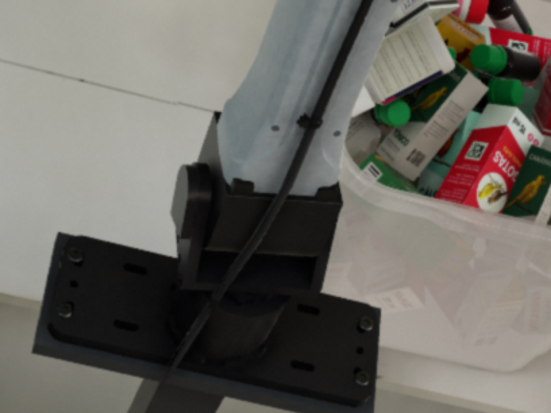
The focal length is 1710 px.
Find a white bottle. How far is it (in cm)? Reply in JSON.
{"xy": [400, 74], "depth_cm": 126.0}
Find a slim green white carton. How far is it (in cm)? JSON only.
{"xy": [427, 111], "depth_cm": 129.2}
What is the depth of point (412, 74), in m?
1.261
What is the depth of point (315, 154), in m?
0.905
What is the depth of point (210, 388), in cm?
102.9
